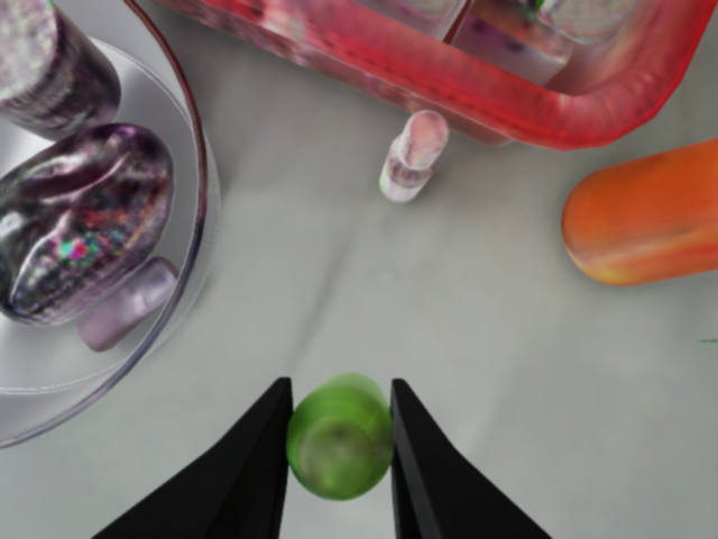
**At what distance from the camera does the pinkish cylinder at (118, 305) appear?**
The estimated depth of the pinkish cylinder at (118, 305) from the camera is 198 mm.

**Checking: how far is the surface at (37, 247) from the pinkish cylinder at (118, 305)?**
The pinkish cylinder at (118, 305) lies at a distance from the surface at (37, 247) of about 39 mm.

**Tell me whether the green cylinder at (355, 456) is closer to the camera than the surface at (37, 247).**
Yes

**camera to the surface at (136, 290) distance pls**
From the viewpoint of this photo, the surface at (136, 290) is 199 mm away.

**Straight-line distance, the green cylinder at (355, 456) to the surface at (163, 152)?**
The distance of the green cylinder at (355, 456) from the surface at (163, 152) is about 161 mm.

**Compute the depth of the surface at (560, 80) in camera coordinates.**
The camera's distance to the surface at (560, 80) comes out to 195 mm.

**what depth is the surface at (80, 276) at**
The picture puts the surface at (80, 276) at a depth of 186 mm.

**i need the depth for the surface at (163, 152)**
The camera is separated from the surface at (163, 152) by 196 mm.

